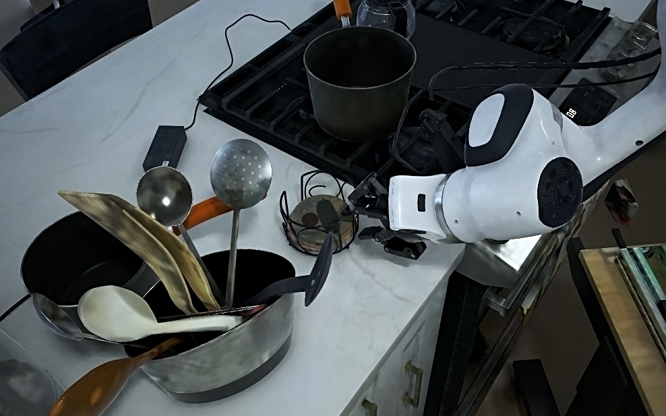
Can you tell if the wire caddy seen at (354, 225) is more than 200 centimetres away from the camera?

no

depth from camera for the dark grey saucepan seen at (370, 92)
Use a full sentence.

From the look of it, the dark grey saucepan seen at (370, 92) is 94.0 centimetres from the camera.

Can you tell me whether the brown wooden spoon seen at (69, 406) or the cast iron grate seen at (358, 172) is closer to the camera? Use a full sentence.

Of the two, the brown wooden spoon seen at (69, 406) and the cast iron grate seen at (358, 172), the one nearest the camera is the brown wooden spoon.

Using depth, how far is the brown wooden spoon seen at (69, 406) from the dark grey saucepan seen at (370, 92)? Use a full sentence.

The dark grey saucepan seen at (370, 92) lies at a distance from the brown wooden spoon seen at (69, 406) of about 62.9 centimetres.

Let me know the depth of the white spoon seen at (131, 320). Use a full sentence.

The z-distance from the camera to the white spoon seen at (131, 320) is 67.3 centimetres.

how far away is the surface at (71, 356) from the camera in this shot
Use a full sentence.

The estimated depth of the surface at (71, 356) from the camera is 81.3 centimetres.

